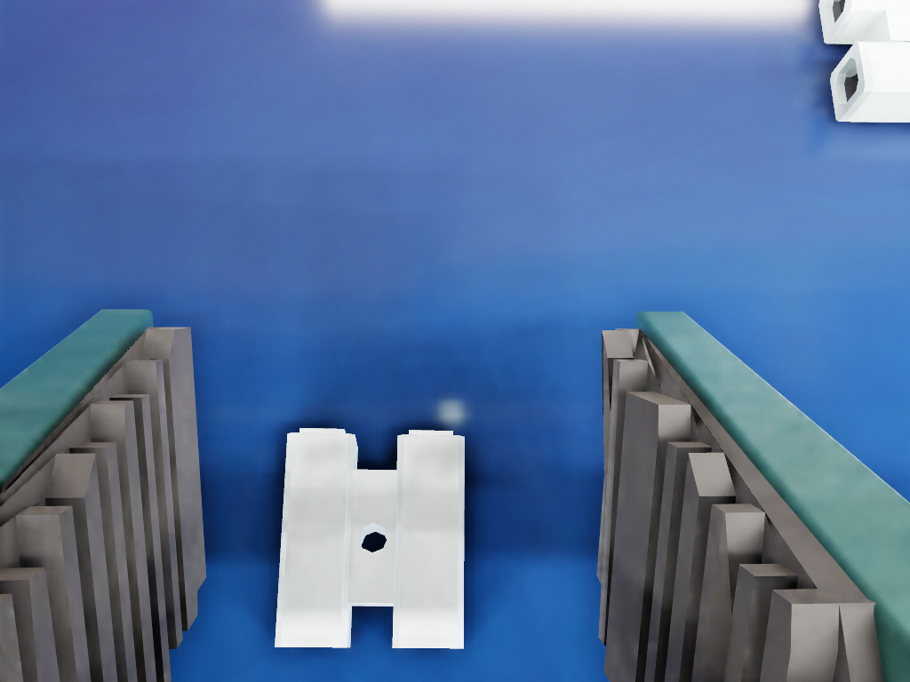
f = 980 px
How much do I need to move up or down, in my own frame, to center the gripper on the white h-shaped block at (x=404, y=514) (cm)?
Estimate: 1.0 cm down.

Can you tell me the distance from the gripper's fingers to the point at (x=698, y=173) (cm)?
Approximately 5.5 cm.

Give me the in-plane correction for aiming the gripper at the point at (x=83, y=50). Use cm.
3.7 cm left and 3.2 cm up, roughly.

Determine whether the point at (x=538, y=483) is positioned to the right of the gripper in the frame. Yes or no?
yes

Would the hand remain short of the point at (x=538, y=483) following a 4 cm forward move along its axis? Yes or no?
no

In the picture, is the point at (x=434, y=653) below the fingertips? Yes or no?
Yes.

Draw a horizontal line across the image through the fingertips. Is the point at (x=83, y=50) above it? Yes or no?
Yes.

